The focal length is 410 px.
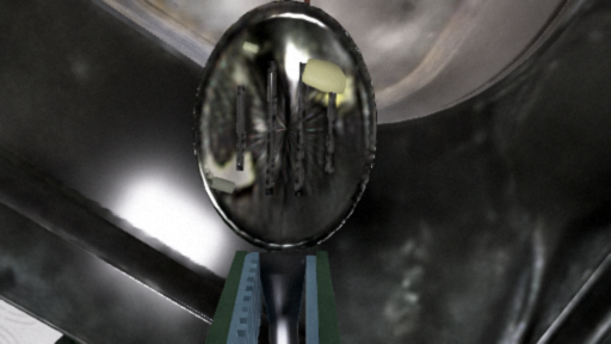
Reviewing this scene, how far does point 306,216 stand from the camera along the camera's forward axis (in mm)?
136

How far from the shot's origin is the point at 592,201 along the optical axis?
174 mm

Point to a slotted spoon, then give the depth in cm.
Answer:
[301,98], 13.4 cm

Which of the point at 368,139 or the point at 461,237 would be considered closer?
the point at 368,139

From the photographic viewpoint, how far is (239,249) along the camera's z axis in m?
0.178

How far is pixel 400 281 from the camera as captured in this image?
7.11 inches

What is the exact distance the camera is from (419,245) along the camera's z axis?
17.8 cm

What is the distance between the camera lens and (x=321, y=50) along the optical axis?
0.129 m

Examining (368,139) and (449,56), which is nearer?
(368,139)

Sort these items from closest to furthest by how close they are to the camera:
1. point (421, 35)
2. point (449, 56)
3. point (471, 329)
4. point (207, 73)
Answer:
1. point (207, 73)
2. point (471, 329)
3. point (449, 56)
4. point (421, 35)

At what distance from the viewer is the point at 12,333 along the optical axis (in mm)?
1156

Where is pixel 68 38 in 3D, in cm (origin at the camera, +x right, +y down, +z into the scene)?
(-9.5, -5.3, 16.3)

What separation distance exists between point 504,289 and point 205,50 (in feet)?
0.810

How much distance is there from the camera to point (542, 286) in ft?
0.594

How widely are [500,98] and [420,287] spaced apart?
88 mm

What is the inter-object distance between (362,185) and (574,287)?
0.123 meters

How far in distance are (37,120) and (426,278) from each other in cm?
17.9

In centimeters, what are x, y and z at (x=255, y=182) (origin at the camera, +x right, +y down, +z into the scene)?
(-1.7, 0.3, 13.7)
